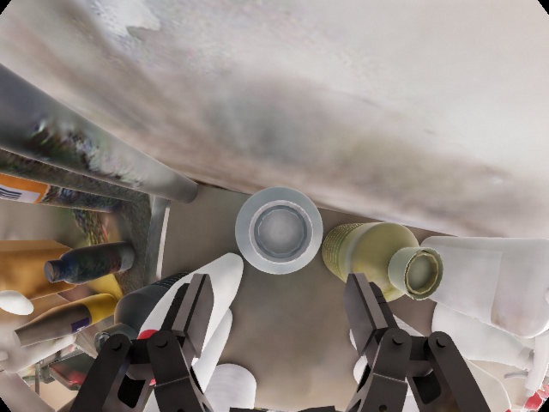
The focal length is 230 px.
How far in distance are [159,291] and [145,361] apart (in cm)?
20.2

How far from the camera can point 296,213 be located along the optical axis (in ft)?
0.507

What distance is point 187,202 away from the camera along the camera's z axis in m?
0.355

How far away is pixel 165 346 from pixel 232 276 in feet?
0.653

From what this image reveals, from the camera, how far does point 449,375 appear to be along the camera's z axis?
0.047 m

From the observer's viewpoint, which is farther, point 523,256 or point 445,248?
point 445,248

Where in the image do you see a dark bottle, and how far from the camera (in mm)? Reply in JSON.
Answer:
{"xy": [99, 258], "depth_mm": 263}

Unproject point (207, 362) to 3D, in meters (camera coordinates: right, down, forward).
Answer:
(-0.070, 0.162, 0.194)

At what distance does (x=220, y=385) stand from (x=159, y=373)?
312 millimetres

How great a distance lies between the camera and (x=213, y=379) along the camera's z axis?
28.8cm

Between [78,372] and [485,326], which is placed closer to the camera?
[485,326]

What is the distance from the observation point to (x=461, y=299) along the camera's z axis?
21.1 centimetres

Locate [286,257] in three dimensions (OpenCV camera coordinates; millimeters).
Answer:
(9, 37, 159)

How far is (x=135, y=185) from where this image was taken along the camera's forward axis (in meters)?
0.202

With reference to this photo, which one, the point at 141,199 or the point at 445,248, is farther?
the point at 141,199

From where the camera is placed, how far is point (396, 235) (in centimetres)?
19.8

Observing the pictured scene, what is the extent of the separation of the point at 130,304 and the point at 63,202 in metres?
0.181

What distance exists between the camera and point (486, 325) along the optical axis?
0.691 feet
